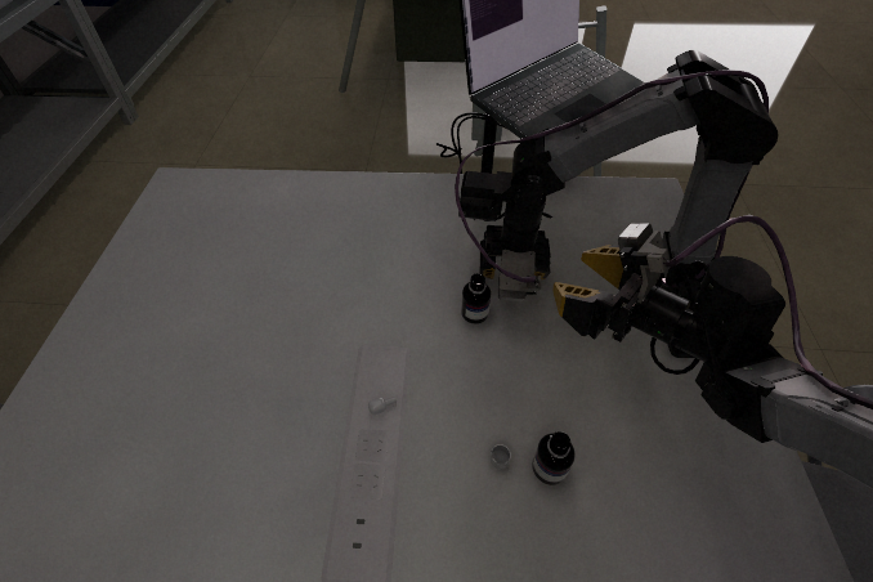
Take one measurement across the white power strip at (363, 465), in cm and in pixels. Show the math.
Real size ≈ 8.5 cm
Edges: (340, 464), (400, 469)
Size in the image = √((400 − 340)² + (469 − 464)²) = 60 px
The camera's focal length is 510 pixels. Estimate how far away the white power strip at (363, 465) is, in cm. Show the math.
Depth = focal length × real size / size in the image = 510 × 8.5 / 60 = 72.2 cm
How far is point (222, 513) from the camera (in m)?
0.672
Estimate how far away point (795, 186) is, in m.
2.151
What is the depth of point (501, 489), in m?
0.683
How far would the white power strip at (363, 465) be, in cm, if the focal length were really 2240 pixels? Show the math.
Depth = focal length × real size / size in the image = 2240 × 8.5 / 60 = 317.3 cm
